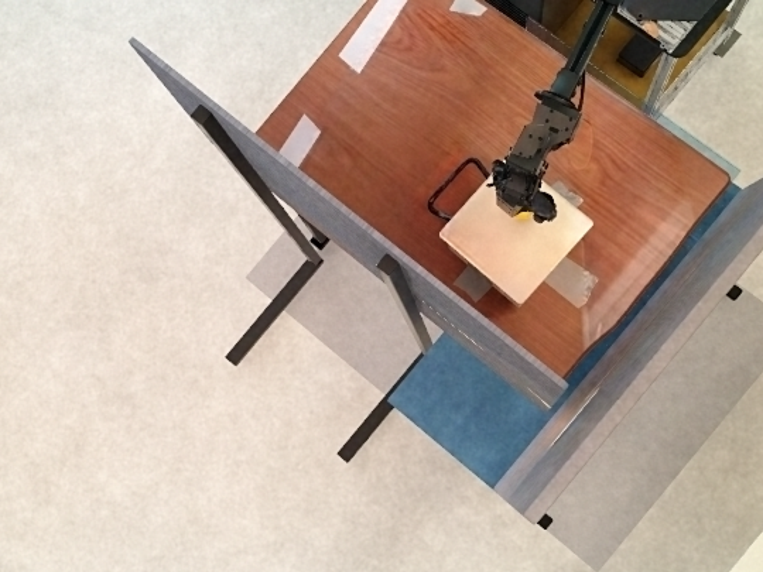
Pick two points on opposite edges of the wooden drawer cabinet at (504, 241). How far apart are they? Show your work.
True size ≈ 17.5 cm
Edge pixels: (444, 241), (579, 241)
Size in pixels = 579 - 444 = 135 px
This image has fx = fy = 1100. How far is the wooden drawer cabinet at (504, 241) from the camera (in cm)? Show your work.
Depth = focal length × true size / size in pixels = 1100 × 17.5 / 135 = 142.6 cm
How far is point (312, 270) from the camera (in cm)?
222.4
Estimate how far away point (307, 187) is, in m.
1.299
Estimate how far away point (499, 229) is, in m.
1.446
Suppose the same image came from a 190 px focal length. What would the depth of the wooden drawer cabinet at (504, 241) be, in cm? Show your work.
Depth = focal length × true size / size in pixels = 190 × 17.5 / 135 = 24.6 cm
